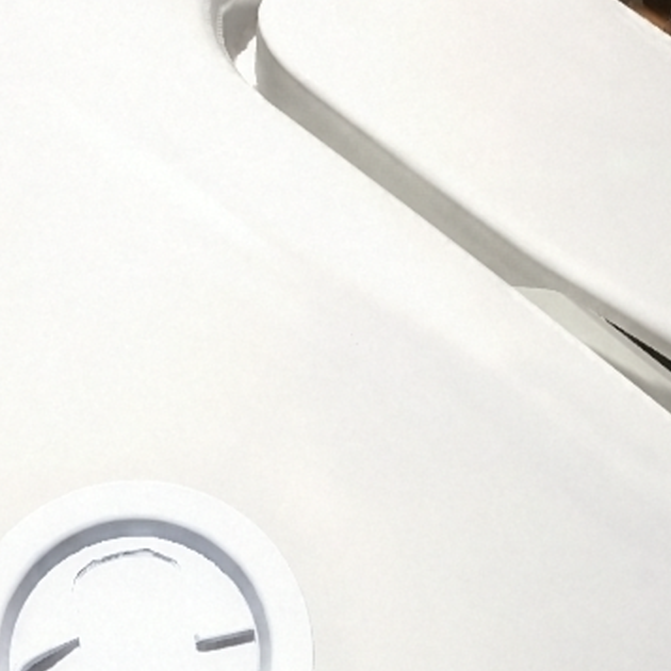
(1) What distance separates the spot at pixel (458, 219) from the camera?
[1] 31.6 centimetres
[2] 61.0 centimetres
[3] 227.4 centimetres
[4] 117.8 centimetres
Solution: 1
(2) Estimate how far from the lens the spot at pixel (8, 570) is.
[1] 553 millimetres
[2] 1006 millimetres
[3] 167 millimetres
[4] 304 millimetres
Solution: 3
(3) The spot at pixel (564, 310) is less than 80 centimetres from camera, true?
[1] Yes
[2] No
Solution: 1
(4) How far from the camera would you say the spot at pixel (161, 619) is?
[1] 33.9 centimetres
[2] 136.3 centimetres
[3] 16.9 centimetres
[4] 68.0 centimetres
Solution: 3
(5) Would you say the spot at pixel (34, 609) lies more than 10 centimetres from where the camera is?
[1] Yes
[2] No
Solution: 1
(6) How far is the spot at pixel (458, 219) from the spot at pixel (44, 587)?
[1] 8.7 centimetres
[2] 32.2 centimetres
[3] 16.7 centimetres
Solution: 3
